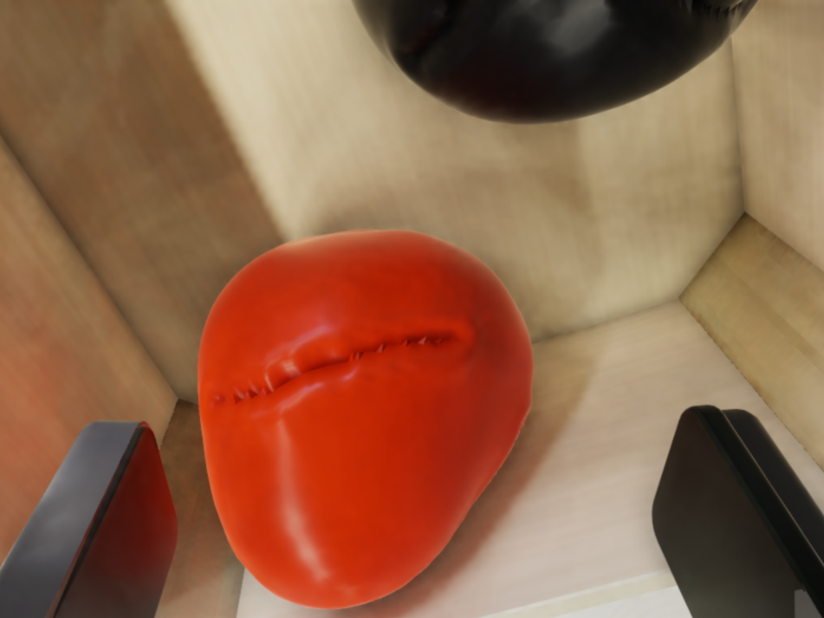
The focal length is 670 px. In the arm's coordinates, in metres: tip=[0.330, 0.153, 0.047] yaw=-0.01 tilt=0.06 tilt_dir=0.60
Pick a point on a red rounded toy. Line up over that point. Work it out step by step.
Red rounded toy: pixel (338, 357)
Spot straight below the gripper: (421, 424)
Error right in the picture ≈ -0.010 m
Error up in the picture ≈ 0.009 m
Picture right, in the arm's axes = (cos(yaw), sin(yaw)) = (cos(-0.01), sin(-0.01)) = (1.000, -0.010)
Picture up, in the arm's axes = (-sin(yaw), cos(yaw)) = (0.010, 1.000)
Move = error right × picture right + error up × picture up = -0.010 × (1.000, -0.010) + 0.009 × (0.010, 1.000) = (-0.010, 0.009) m
Target = tip + move = (0.330, 0.153) + (-0.010, 0.009) = (0.320, 0.162) m
Length of the move = √((-0.010)² + 0.009²) = 0.013 m
Lined up before the move (within 0.02 m)? 0.013 < 0.02, so yes
